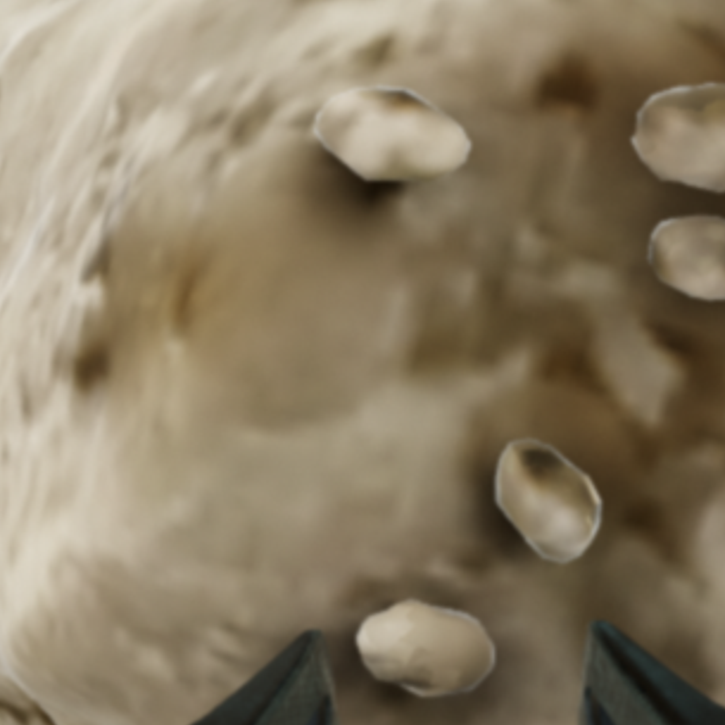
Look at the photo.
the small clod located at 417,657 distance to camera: 7.8 cm.
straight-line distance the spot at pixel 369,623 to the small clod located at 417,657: 1.1 cm.
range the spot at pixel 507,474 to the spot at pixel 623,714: 4.4 cm.
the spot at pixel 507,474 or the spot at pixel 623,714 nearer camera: The spot at pixel 623,714.
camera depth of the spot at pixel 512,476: 8.5 cm.
